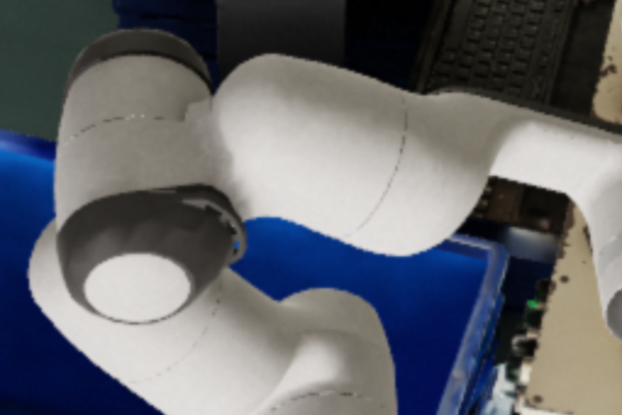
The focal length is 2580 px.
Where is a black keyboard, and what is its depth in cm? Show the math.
Position in the image: (493, 45)
Opposite edges: (456, 7), (563, 36)
Size in pixels = √((563 − 456)² + (36 − 7)²) = 111 px
True size ≈ 12.6 cm
Distance from the camera = focal length × true size ÷ size in pixels = 2580 × 12.6 ÷ 111 = 292.9 cm
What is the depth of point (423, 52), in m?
2.818
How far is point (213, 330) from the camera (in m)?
1.806
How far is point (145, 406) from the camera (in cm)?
288.7
